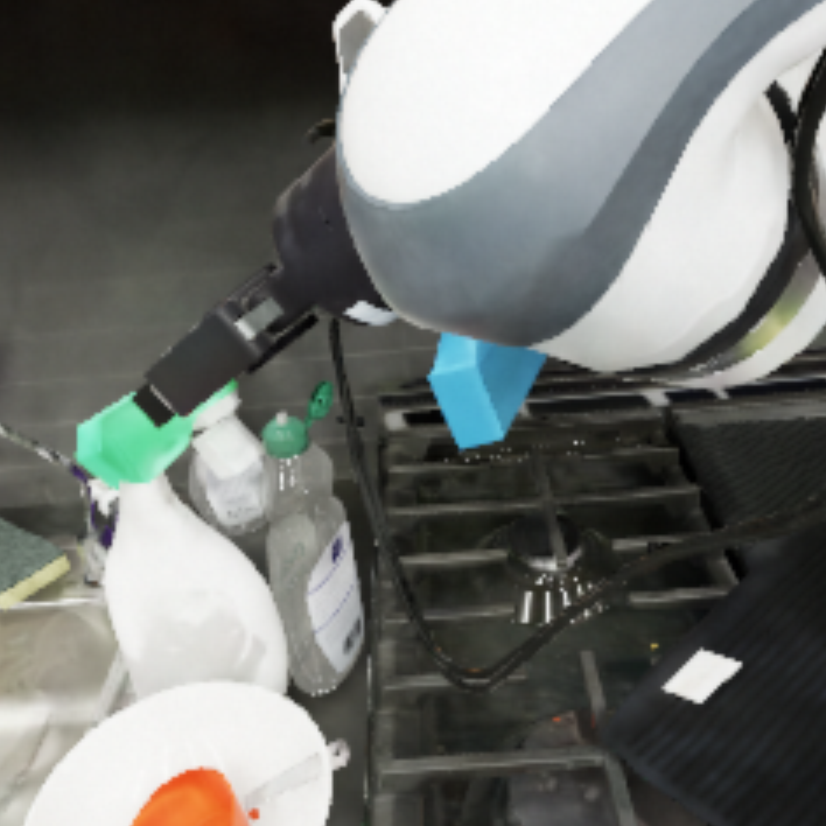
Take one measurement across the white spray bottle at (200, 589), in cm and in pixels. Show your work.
Physical size: about 9.9 cm
Endpoints: (112, 619), (258, 570)
Size in the image = sqrt((258 - 112)^2 + (619 - 570)^2) = 154 px
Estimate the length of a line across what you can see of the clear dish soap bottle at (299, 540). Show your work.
Physical size: about 6.2 cm
Endpoints: (266, 545), (349, 533)
Size in the image = sqrt((349 - 266)^2 + (545 - 533)^2) = 84 px
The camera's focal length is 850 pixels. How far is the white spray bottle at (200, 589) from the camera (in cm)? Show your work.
Depth = focal length * physical size / size in the image = 850 * 9.9 / 154 = 54.6 cm
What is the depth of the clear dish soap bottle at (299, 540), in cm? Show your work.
Depth = focal length * physical size / size in the image = 850 * 6.2 / 84 = 62.7 cm
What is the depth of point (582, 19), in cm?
16.8
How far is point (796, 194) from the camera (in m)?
0.217
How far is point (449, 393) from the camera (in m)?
0.344
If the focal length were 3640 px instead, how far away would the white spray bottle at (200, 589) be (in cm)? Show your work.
Depth = focal length * physical size / size in the image = 3640 * 9.9 / 154 = 234.0 cm
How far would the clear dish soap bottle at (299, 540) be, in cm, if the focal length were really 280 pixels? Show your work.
Depth = focal length * physical size / size in the image = 280 * 6.2 / 84 = 20.7 cm
